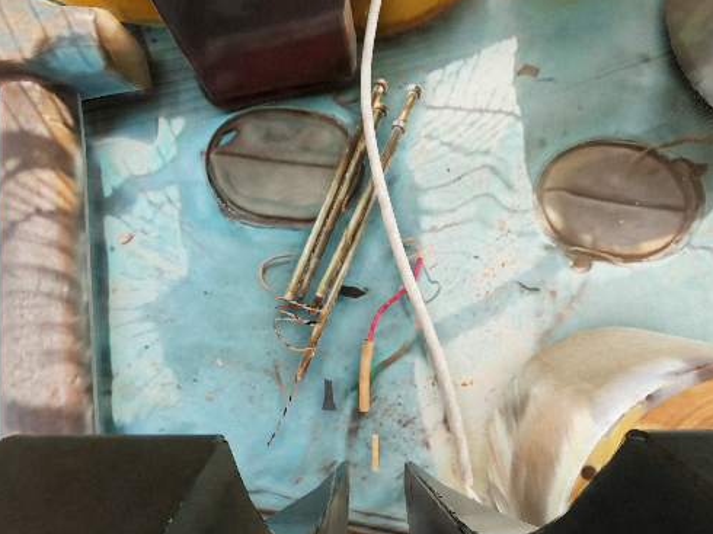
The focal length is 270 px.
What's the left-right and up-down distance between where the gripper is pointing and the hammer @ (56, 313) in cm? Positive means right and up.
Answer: [-13.1, 5.5]
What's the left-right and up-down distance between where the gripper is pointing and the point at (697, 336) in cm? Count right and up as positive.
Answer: [15.4, 3.6]
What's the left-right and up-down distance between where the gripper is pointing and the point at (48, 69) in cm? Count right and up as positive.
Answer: [-13.3, 15.1]
